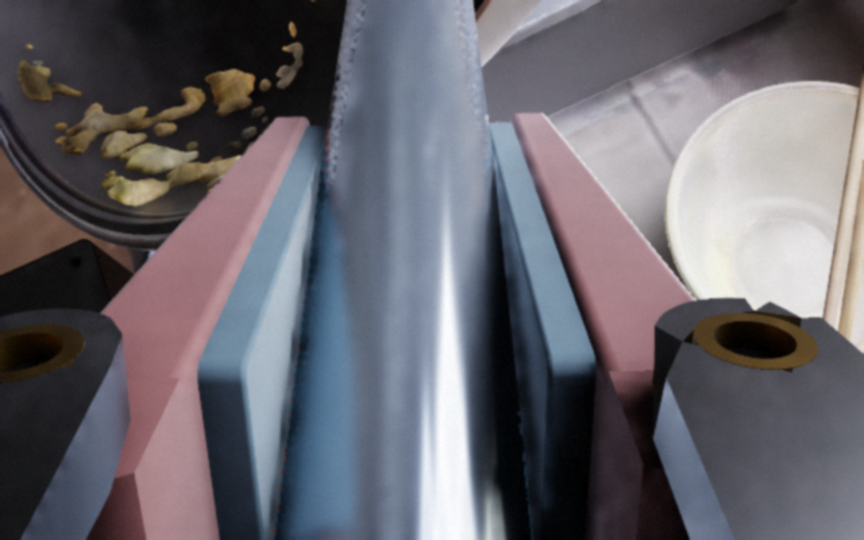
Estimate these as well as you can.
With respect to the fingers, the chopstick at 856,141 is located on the right.
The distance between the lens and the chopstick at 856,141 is thirty-eight centimetres.
